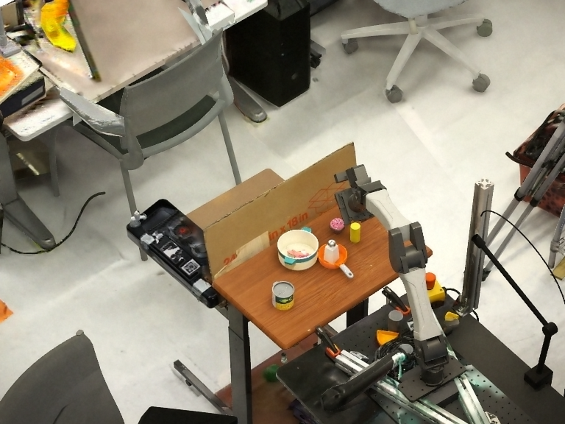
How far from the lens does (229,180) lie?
589.9 cm

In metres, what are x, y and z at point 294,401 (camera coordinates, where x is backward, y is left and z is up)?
(-4.992, -0.041, -0.640)

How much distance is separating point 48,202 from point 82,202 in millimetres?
130

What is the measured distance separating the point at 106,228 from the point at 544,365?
2114mm

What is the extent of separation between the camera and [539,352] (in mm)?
5238

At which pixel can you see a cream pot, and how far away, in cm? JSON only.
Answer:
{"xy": [290, 241], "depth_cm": 456.6}

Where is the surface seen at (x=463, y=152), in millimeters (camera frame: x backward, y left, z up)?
(-6000, -733, 240)

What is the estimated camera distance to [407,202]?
5794 millimetres

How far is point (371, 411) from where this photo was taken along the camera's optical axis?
164.40 inches

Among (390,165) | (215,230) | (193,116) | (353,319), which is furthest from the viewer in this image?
(390,165)

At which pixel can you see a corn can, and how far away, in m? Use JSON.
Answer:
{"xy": [288, 300], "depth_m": 4.364}

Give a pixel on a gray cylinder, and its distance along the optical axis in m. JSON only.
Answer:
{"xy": [394, 320], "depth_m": 4.319}

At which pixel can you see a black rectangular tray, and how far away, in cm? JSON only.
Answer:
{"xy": [163, 222], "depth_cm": 476.7}

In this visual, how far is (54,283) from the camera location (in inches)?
216.96

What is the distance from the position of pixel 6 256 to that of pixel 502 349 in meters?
2.13

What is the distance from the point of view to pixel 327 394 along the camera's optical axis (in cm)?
416.5

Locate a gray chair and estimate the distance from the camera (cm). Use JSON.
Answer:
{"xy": [177, 93], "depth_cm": 526.1}

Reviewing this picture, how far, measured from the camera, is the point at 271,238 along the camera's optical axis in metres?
4.62

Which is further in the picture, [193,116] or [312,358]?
[193,116]

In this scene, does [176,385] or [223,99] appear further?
[223,99]

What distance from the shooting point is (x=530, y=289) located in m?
5.45

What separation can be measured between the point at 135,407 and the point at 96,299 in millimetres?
533

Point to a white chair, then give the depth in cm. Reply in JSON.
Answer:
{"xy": [420, 8], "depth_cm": 593.6}
